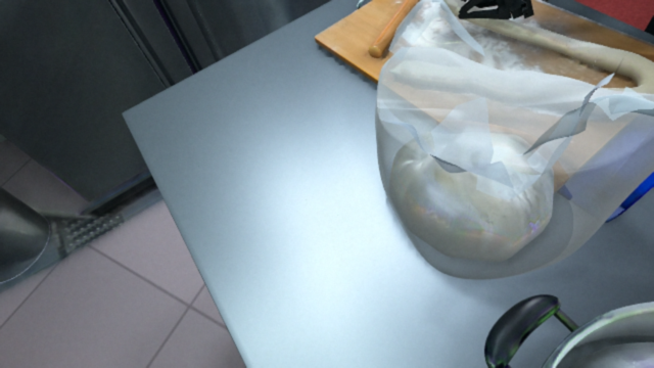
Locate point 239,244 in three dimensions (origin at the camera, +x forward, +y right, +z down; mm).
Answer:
(546, -121, 84)

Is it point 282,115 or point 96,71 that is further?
point 96,71

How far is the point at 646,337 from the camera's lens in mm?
393

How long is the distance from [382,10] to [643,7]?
5.744 feet

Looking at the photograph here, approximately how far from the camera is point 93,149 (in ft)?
4.519

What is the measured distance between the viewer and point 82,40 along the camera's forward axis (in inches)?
44.73

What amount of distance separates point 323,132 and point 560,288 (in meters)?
0.388

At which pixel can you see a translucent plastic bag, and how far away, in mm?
(543, 186), 366 mm

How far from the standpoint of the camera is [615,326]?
0.355 m

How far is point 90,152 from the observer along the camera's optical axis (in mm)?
1378

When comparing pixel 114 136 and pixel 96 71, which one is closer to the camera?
pixel 96 71

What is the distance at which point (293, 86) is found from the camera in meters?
0.710

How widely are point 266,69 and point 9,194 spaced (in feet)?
4.367

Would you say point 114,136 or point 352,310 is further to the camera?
point 114,136

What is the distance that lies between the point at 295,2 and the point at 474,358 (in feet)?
4.393

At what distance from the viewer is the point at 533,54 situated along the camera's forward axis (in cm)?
63.7

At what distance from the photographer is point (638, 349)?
0.361m

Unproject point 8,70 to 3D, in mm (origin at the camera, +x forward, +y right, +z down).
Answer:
(1084, -877, -314)
